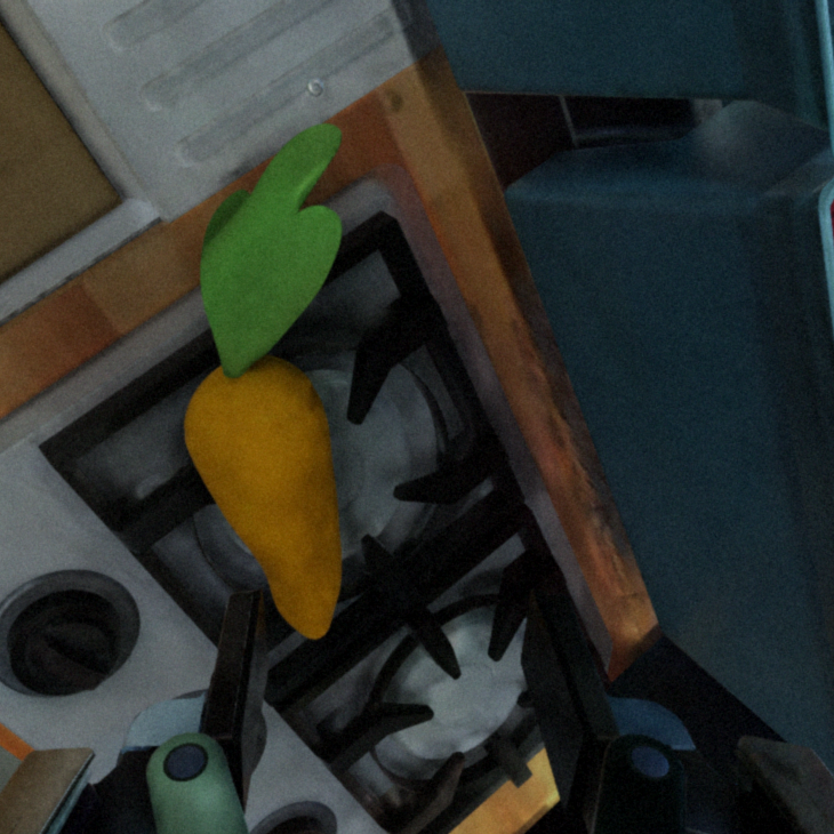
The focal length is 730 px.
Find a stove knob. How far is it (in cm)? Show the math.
Position in the image: (46, 640)
Endpoints: (7, 642), (121, 642)
Span in the image = 121 - 7 = 114 px
Physical span ≈ 3.6 cm
Depth = focal length · physical span / span in the image = 730 · 3.6 / 114 = 23.1 cm
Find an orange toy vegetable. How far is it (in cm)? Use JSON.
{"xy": [251, 463], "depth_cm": 20.2}
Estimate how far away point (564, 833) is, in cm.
80.0
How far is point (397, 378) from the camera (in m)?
0.275
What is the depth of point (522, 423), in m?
0.331
